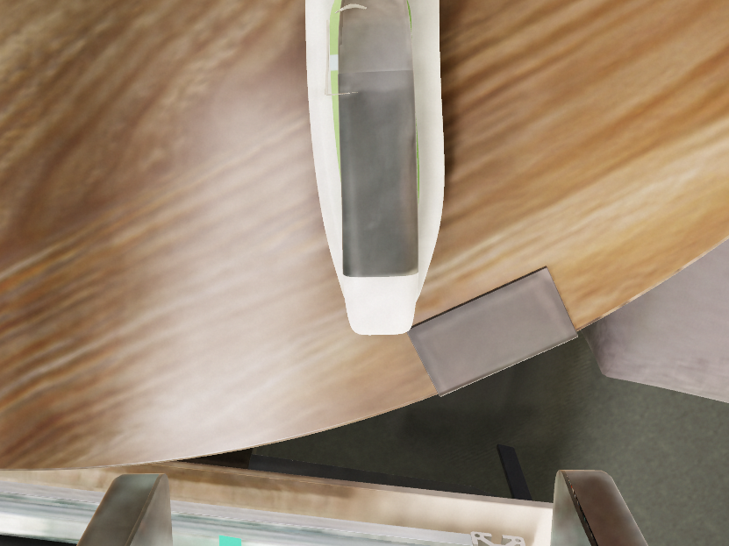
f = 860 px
What's the z-distance of the brush at 396,74 from the camera in cm? -> 20.0 cm
At what distance from the camera does the spot at 489,445 appear in cm? -> 144.3 cm
How far back from the lens is the spot at 457,371 in cm? -> 29.2 cm
